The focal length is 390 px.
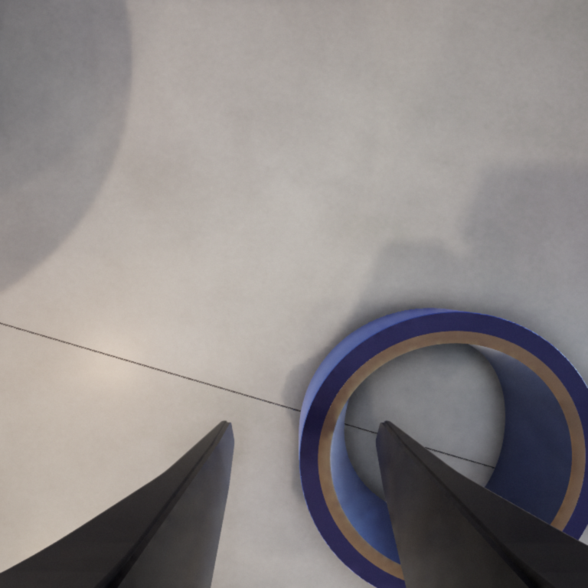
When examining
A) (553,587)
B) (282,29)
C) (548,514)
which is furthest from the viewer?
(282,29)

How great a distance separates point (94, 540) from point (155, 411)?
102 mm

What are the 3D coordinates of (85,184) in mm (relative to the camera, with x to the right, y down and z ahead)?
(-80, -42, 150)

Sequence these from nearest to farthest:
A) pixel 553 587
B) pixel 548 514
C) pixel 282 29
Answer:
pixel 553 587 < pixel 548 514 < pixel 282 29

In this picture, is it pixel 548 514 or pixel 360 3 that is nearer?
pixel 548 514

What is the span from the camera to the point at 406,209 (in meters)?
0.15

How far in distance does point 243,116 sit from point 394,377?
0.12m

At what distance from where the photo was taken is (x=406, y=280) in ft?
0.50

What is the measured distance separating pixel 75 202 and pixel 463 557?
0.16 metres

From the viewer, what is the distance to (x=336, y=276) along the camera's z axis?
15.1 centimetres

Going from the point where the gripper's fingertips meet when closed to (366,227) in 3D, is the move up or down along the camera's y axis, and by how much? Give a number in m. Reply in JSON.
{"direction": "up", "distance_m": 0.066}

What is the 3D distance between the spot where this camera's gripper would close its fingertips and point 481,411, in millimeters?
78

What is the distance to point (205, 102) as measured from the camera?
0.493ft

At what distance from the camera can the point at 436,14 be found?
0.15 meters

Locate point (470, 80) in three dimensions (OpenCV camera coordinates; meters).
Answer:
(0.068, -0.082, 0.151)

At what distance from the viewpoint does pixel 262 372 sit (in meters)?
0.15

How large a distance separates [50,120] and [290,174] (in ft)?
0.31

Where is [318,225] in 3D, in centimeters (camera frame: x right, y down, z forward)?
(1.0, -2.6, 15.1)

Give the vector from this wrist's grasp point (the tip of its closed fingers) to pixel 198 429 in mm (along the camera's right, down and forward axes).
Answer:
(-40, 12, 35)

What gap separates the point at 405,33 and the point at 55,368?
186 millimetres

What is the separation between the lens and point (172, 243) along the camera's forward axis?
0.495 feet

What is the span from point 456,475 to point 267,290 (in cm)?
9.4

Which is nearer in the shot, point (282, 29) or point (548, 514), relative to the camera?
point (548, 514)

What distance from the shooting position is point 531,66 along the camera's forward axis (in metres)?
0.15

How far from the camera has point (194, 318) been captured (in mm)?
151

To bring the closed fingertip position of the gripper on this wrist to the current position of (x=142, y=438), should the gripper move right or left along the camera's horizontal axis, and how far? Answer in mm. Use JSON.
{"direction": "left", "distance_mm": 62}
